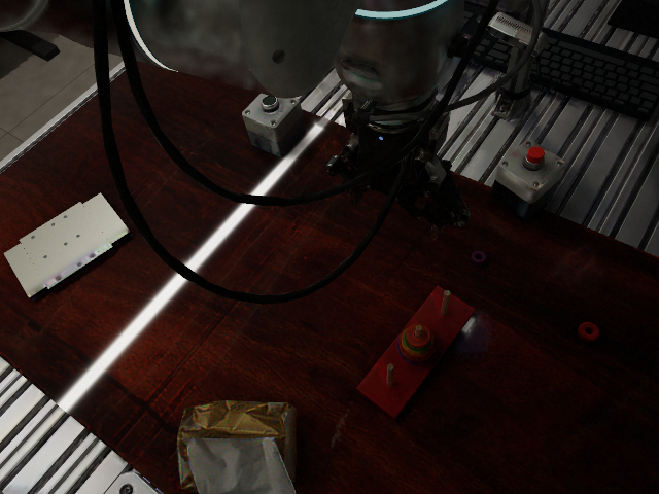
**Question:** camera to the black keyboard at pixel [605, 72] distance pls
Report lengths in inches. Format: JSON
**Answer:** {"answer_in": 36.1}

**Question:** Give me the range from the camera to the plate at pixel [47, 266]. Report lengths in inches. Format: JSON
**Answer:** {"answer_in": 32.4}

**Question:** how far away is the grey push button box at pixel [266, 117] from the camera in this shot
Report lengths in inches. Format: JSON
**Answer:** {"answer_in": 33.8}

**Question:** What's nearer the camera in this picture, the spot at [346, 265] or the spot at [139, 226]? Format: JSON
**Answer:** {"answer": "spot at [139, 226]"}

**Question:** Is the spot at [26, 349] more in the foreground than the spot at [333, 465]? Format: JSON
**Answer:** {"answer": false}

